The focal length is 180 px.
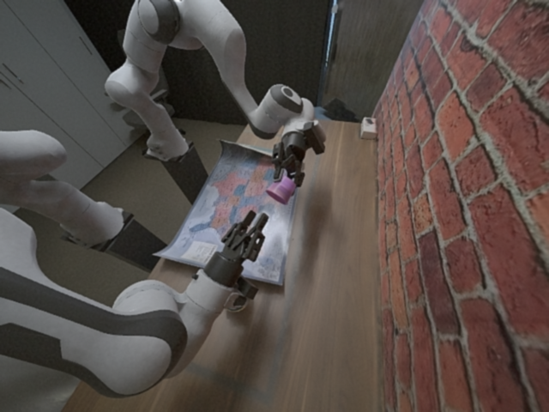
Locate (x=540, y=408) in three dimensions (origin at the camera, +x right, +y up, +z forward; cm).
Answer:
(26.3, -20.0, 18.2)

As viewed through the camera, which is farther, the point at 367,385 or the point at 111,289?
the point at 111,289

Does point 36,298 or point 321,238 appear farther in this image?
point 321,238

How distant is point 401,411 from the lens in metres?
0.37

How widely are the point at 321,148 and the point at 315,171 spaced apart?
36.3 centimetres

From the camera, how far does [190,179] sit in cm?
108.4

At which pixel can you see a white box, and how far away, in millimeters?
(371, 130), 960 millimeters

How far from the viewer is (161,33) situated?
19.82 inches

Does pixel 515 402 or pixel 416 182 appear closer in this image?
pixel 515 402

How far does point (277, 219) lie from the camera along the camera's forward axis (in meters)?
0.73

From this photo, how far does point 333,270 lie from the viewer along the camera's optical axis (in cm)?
60.9

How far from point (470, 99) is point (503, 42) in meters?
0.09

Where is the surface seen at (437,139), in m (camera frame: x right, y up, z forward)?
(0.388, 0.158, 0.437)

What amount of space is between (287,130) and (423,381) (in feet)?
2.01

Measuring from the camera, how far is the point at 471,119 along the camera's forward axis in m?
0.35

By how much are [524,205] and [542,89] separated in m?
0.16

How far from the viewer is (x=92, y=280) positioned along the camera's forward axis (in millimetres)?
1509

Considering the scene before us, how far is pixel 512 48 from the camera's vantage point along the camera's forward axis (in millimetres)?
303
